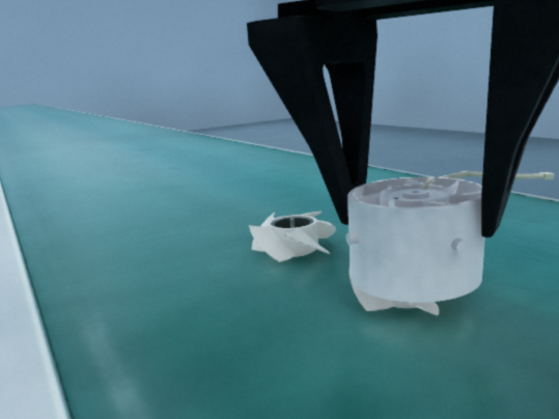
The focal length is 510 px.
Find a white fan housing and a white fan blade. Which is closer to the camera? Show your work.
White fan housing: at (439, 238), depth ≈ 16.8 cm
White fan blade: at (304, 234), depth ≈ 24.7 cm
Comparison: 16.8 < 24.7
Answer: white fan housing
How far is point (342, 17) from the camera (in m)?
0.179
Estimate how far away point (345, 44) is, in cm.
18.3
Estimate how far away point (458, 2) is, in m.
0.172
